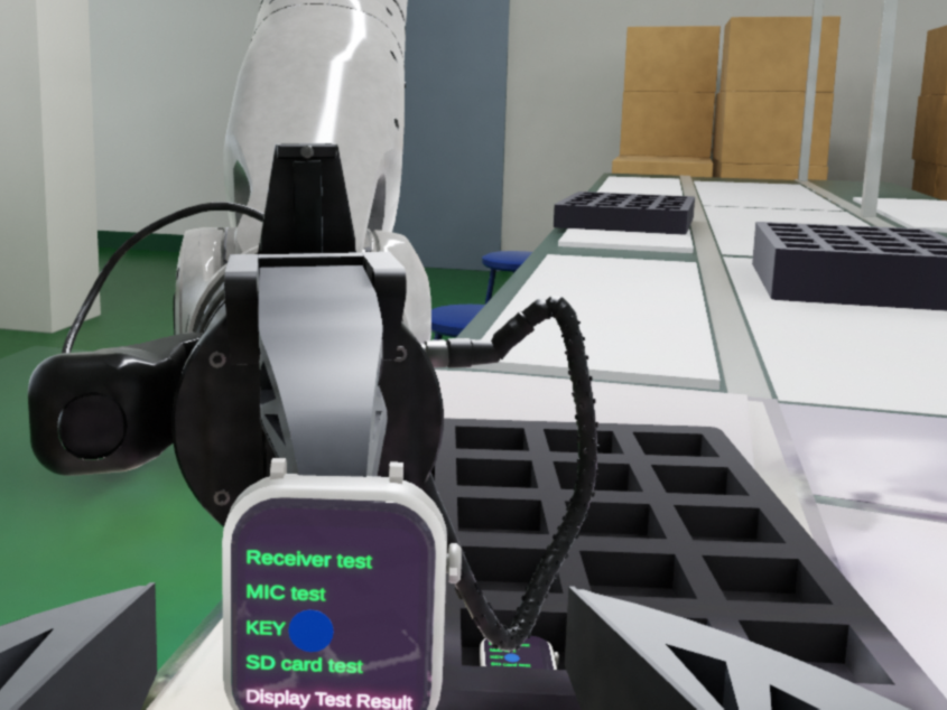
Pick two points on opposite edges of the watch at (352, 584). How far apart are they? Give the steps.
Actual size: about 3.6 cm
Edge pixels: (223, 584), (445, 584)
Apparent size = 445 - 223 = 222 px
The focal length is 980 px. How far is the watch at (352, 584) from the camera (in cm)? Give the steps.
Distance = focal length * actual size / apparent size = 980 * 3.6 / 222 = 15.9 cm
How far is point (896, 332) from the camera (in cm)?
136.8
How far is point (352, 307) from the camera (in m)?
0.201
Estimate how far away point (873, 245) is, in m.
1.615
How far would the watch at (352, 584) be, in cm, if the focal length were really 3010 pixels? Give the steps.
Distance = focal length * actual size / apparent size = 3010 * 3.6 / 222 = 48.8 cm
